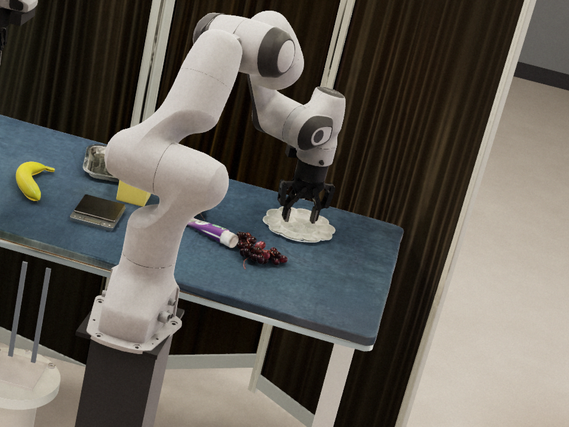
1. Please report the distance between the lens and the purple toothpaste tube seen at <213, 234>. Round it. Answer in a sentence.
The depth is 11 ft.
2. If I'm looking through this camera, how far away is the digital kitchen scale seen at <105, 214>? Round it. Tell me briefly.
Maybe 11 ft.
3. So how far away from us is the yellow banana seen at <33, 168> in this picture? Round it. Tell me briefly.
Depth: 11 ft.
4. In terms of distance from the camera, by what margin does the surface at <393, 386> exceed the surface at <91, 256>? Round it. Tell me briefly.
Around 2 ft deeper.
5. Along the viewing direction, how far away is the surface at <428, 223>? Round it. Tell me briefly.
12 ft or so.
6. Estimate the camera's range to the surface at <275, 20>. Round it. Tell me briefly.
Around 10 ft.
